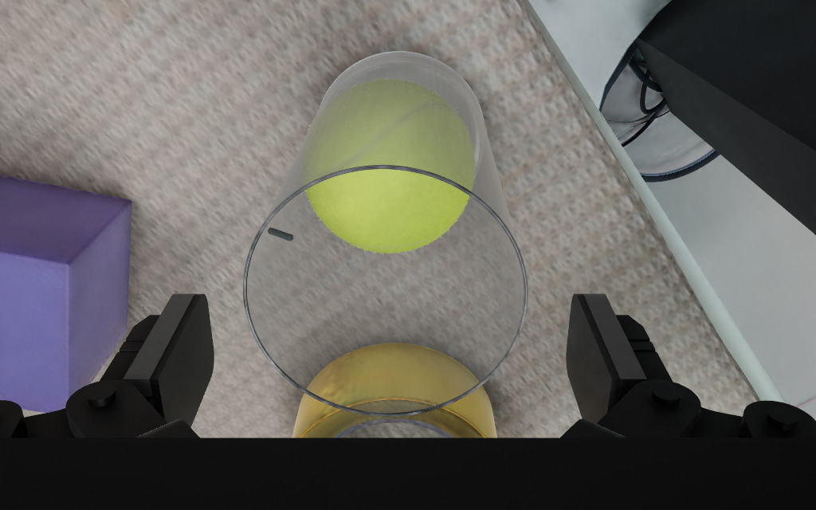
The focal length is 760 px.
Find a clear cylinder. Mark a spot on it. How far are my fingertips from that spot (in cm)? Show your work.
Where the fingertips would meet: pixel (390, 315), depth ~ 18.7 cm
Clear cylinder: pixel (362, 304), depth ~ 27.1 cm
Ahead = object depth - fingertip depth = 27.1 - 18.7 = 8.4 cm
Right of the fingertips ~ -1.2 cm
Down from the fingertips ~ 0.3 cm
Total distance = sqrt(ahead**2 + right**2 + down**2) = sqrt(8.4**2 + (-1.2)**2 + 0.3**2) = 8.5 cm
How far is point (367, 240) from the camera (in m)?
0.280
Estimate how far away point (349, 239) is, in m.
0.285
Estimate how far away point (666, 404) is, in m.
0.134
